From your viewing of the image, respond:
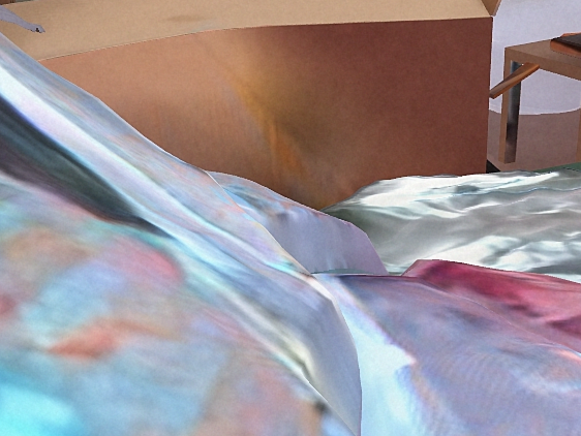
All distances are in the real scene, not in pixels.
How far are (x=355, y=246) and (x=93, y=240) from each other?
0.257 meters

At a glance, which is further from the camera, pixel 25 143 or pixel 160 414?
pixel 25 143

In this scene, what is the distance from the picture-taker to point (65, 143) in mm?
368

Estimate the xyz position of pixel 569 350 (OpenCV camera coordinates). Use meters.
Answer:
(0.144, 0.069, 0.393)

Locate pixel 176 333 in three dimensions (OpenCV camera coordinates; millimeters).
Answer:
(-41, 41, 273)

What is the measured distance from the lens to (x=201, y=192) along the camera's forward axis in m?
0.427

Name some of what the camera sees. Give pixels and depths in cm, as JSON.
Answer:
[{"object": "thin grey strip", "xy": [9, 16], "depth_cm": 51.8}]

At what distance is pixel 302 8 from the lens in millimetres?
791

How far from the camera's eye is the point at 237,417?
0.833ft

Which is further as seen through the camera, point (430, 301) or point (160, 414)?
point (430, 301)

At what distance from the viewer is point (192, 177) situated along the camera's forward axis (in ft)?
1.446

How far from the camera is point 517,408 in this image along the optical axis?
13.40 inches

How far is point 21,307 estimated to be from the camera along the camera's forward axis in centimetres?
24.6

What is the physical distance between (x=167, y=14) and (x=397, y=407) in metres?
0.561

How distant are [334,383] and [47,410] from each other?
0.461 feet

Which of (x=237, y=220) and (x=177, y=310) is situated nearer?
(x=177, y=310)

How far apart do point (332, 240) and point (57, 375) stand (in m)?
0.293

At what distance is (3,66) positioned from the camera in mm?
408
